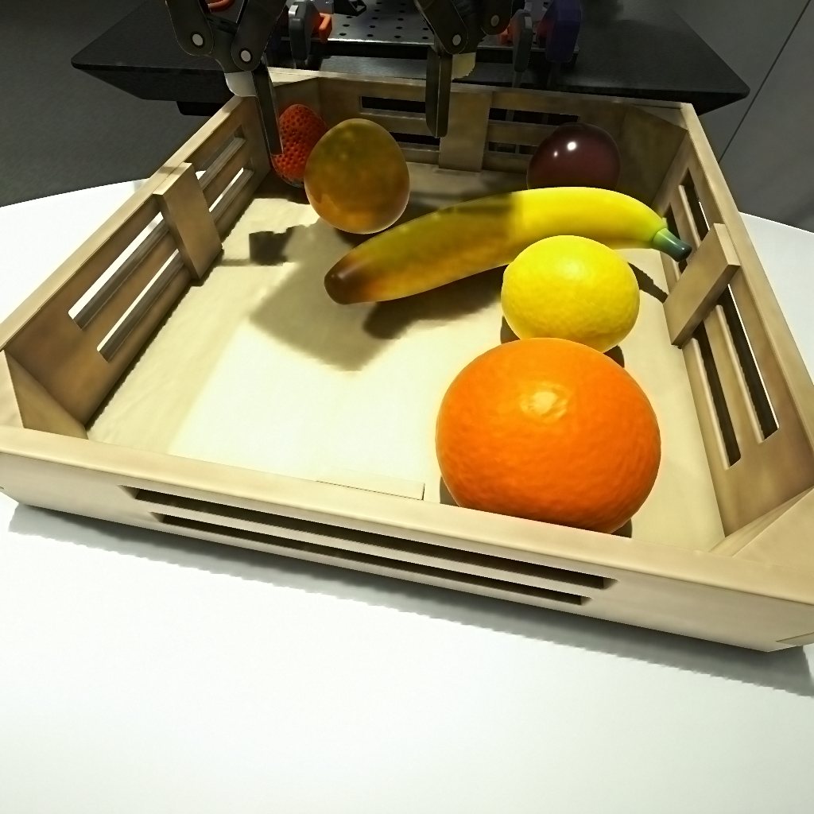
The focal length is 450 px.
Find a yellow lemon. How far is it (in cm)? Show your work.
Location: (604, 312)
Edge pixels: (503, 280), (639, 302)
Size in the image = √((639 − 503)² + (302 − 280)²) = 138 px
Physical size ≈ 5.7 cm
Distance from the camera = focal length × physical size / size in the image = 450 × 5.7 / 138 = 18.6 cm
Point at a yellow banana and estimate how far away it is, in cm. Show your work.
Location: (463, 236)
Edge pixels: (338, 260), (660, 218)
Size in the image = √((660 − 338)² + (260 − 218)²) = 325 px
Physical size ≈ 16.4 cm
Distance from the camera = focal length × physical size / size in the image = 450 × 16.4 / 325 = 22.7 cm
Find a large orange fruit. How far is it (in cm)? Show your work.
Location: (563, 446)
Edge pixels: (438, 409), (661, 450)
Size in the image = √((661 − 438)² + (450 − 409)²) = 227 px
Physical size ≈ 6.6 cm
Distance from the camera = focal length × physical size / size in the image = 450 × 6.6 / 227 = 13.1 cm
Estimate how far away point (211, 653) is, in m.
0.148
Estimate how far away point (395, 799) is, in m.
0.128
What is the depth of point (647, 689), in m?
0.144
